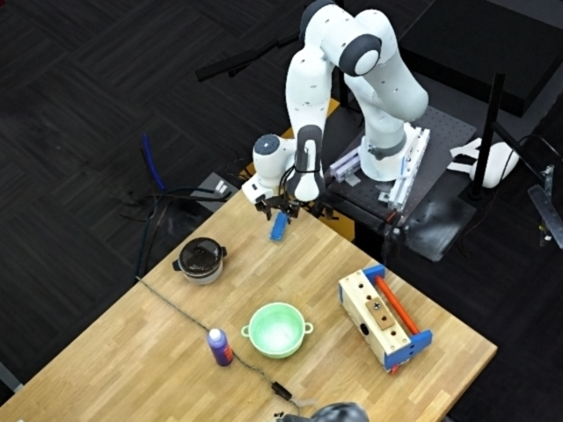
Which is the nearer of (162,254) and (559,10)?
(559,10)

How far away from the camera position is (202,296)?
225.0 centimetres

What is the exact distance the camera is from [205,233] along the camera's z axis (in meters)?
2.373

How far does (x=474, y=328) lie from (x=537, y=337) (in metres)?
0.228

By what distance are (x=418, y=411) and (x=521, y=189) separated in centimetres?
154.5

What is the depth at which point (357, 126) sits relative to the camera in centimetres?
247.9

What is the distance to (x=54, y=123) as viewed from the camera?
373.0cm

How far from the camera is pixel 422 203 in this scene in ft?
7.707

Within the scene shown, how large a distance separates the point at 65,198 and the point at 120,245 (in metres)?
0.384

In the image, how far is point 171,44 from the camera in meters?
3.960

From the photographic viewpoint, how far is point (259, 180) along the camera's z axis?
2.121 metres

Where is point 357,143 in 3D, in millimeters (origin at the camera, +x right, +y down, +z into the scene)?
(244, -216, 2489)

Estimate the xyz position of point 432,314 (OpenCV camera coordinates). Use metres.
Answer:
(0.418, 0.286, 2.148)

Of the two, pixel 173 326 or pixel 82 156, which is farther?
pixel 82 156

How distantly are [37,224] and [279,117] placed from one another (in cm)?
118.2

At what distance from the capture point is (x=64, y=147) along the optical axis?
3.639 metres

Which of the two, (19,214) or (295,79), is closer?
(295,79)
